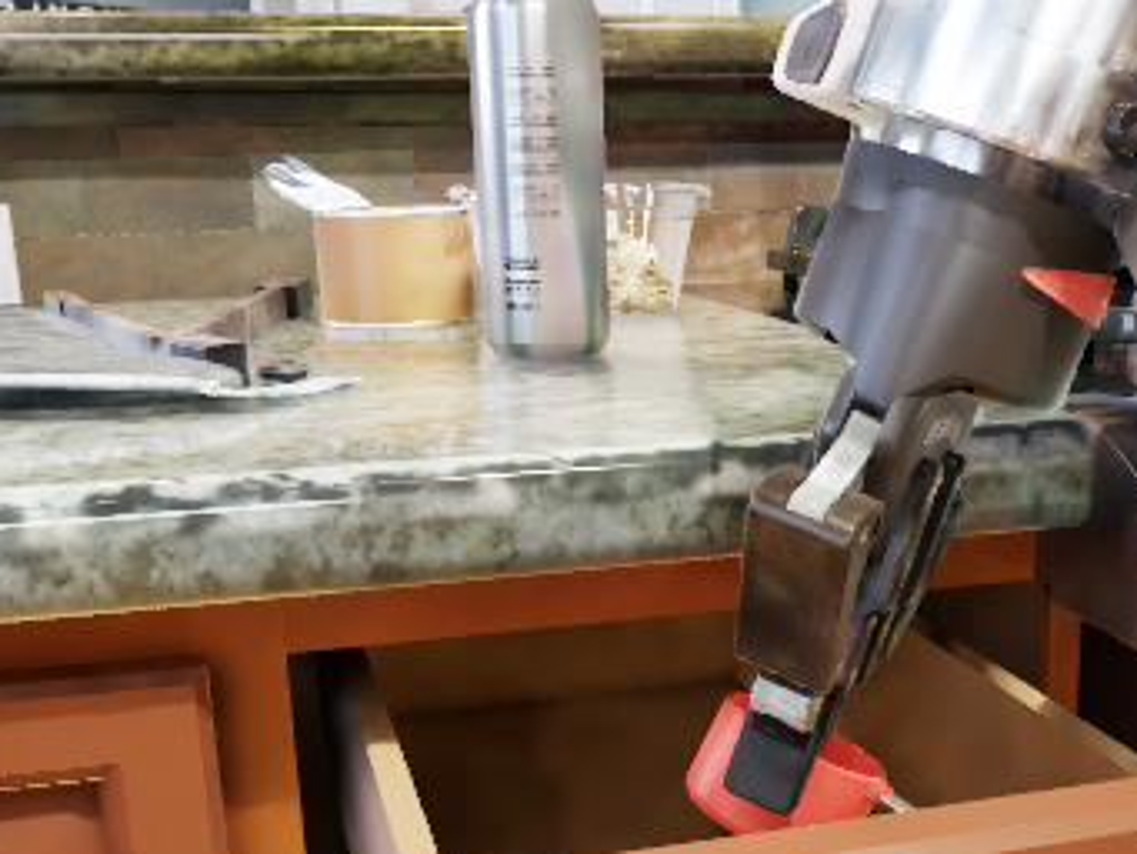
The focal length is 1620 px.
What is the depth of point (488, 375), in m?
0.66
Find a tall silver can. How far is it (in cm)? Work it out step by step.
Location: (525, 48)
Endpoints: (477, 171), (602, 164)
Size in pixels = sqrt((602 - 477)^2 + (171 - 164)^2) = 125 px
Actual size ≈ 5.3 cm
Depth = focal length * actual size / size in pixels = 1620 * 5.3 / 125 = 68.7 cm
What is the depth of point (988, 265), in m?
0.38
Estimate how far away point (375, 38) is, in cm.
96.4
